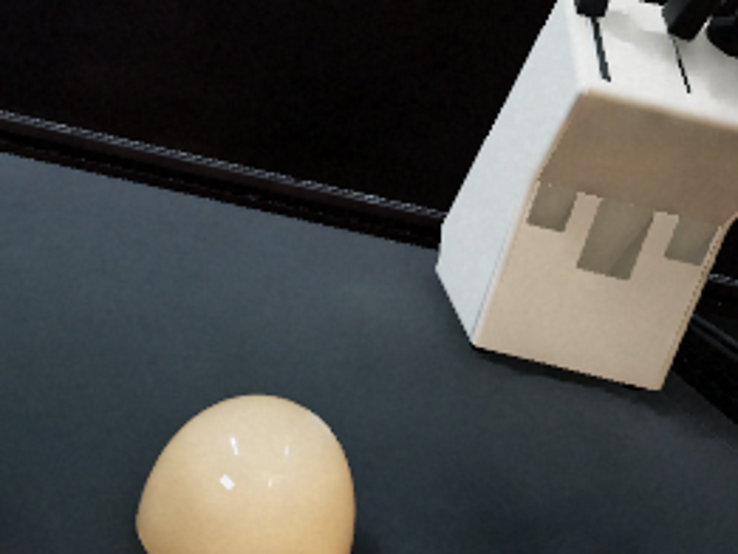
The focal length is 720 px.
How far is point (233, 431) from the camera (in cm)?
13.1
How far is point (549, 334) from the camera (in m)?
0.258
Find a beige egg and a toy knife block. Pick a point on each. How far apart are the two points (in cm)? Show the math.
Beige egg: at (250, 487), depth ≈ 12.4 cm
Toy knife block: at (665, 156), depth ≈ 22.7 cm
Offset in the image plane ≈ 14.5 cm
Depth offset = 22.7 − 12.4 = 10.3 cm
Total distance = √(offset in the image plane² + depth offset²) = √(14.5² + 10.3²) = 17.8 cm
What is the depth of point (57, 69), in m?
0.406
